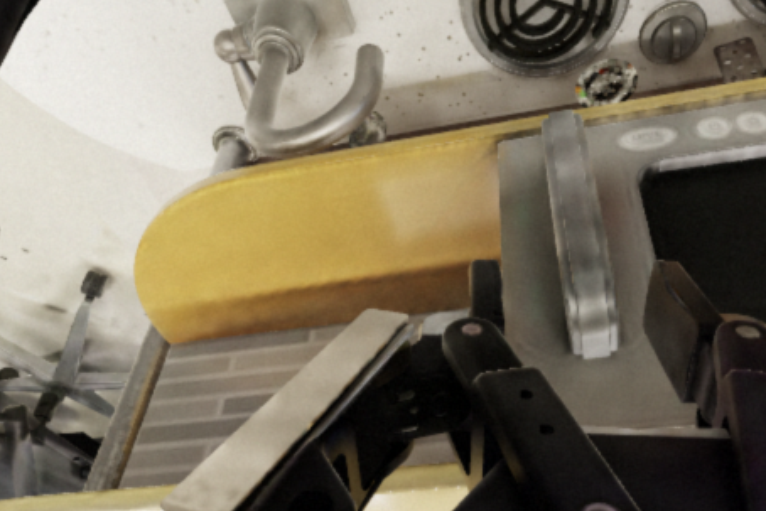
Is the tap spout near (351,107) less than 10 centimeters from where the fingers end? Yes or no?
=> no
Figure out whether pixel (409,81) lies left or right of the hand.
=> left
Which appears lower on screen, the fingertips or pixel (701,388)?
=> pixel (701,388)
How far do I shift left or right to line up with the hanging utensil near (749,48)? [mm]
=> 179 millimeters to the right
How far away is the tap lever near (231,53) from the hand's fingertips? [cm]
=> 41.1 centimeters
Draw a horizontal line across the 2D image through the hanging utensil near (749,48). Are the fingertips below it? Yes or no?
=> yes
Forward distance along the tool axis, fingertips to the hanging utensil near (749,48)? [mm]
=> 336 millimeters
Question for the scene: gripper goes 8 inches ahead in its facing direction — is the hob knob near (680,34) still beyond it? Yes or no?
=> yes
